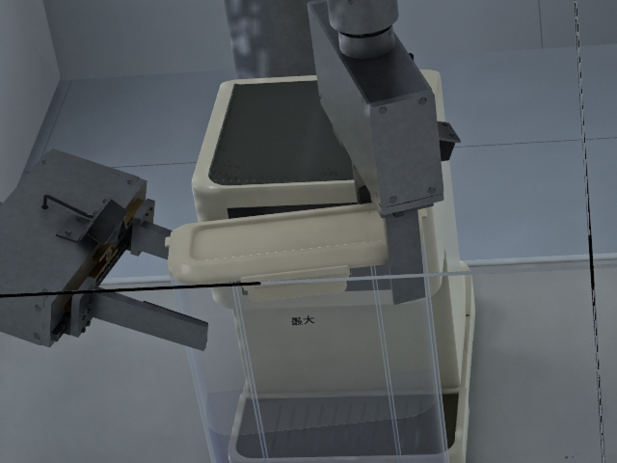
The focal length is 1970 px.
Of point (309, 158) and point (532, 211), which is a longer way from the camera?
A. point (309, 158)
B. point (532, 211)
Answer:
B
I'd like the distance from the camera to point (533, 337).
A. 3.2 metres
B. 0.5 metres
C. 1.8 metres
D. 1.0 metres
Answer:
C
what is distance of point (489, 325) to the camera
A. 0.5 metres
B. 1.0 metres
C. 1.8 metres
Answer:
C
Give me the range from the camera to point (510, 343).
A. 1.8 metres
B. 3.5 metres
Answer:
A
Give me the range from the camera to point (513, 262).
A. 1.9 metres
B. 3.9 metres
Answer:
A
depth from camera for point (449, 192)
A. 1.6 metres
B. 0.8 metres
C. 2.4 metres
D. 1.1 metres
Answer:
A
